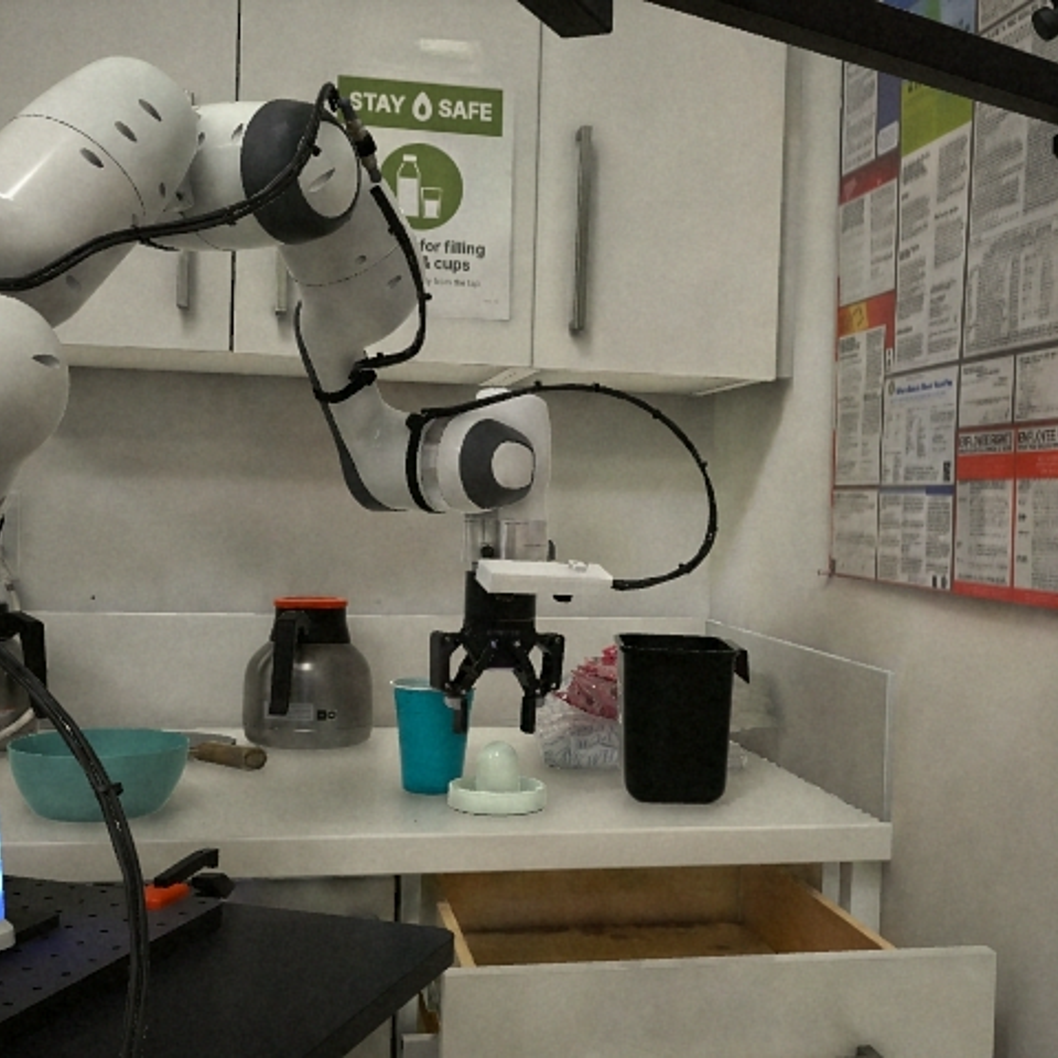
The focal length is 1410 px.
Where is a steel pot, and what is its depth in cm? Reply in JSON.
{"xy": [325, 697], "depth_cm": 173.9}
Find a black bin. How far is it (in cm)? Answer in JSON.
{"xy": [657, 759], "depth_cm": 147.1}
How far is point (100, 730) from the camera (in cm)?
146.8
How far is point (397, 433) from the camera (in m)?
1.37
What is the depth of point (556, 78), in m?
1.66
